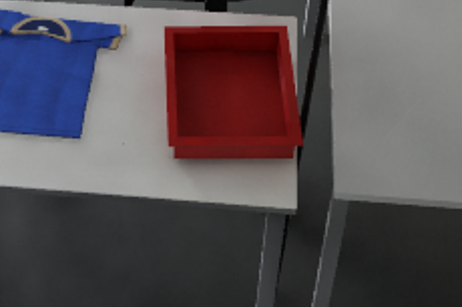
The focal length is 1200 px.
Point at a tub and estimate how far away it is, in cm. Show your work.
Pixel: (207, 109)
Endpoints: (167, 92), (295, 92)
Size in the image = 295 − 167 = 128 px
Actual size ≈ 29.2 cm
Distance = focal length × actual size / size in the image = 1200 × 29.2 / 128 = 273.8 cm
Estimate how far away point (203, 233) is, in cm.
346.3
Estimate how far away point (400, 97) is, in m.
2.803
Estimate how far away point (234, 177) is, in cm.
267.2
